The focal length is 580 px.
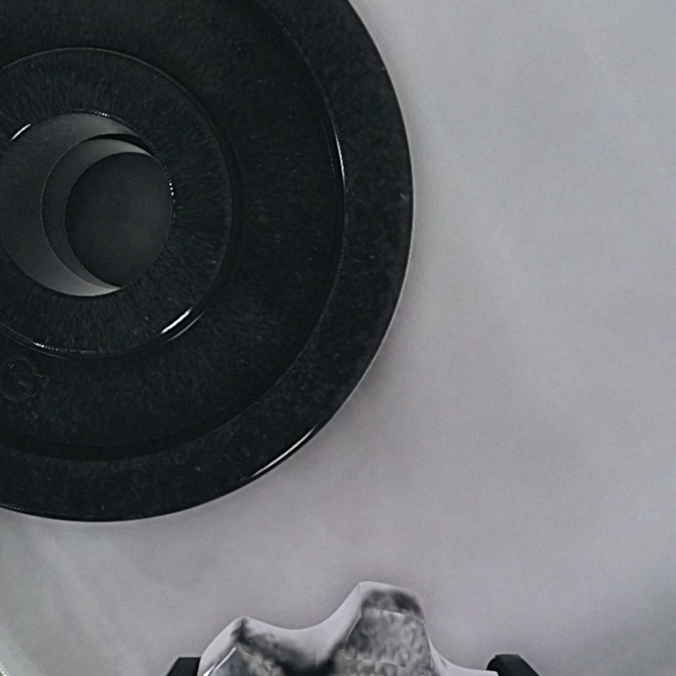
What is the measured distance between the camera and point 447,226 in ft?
0.36

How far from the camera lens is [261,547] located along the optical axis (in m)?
0.12

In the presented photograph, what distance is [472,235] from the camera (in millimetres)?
111

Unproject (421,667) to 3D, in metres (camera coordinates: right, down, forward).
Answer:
(0.012, 0.046, 0.084)

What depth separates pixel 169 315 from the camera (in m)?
0.08

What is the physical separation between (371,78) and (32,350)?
63 millimetres

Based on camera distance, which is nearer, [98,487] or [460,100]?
[98,487]

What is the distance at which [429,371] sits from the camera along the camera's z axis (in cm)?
11.5

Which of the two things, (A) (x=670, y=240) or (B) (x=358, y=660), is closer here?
(B) (x=358, y=660)

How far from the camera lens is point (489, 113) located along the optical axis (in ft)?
0.35

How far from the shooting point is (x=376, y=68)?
0.254 ft

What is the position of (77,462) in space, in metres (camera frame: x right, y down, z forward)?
(-0.038, 0.018, 0.086)

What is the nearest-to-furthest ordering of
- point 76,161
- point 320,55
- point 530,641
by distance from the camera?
point 320,55 < point 76,161 < point 530,641

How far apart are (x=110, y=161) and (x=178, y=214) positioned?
0.04 m

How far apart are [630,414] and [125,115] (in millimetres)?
105

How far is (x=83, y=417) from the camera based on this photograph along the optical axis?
0.287 ft

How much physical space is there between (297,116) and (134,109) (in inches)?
0.89
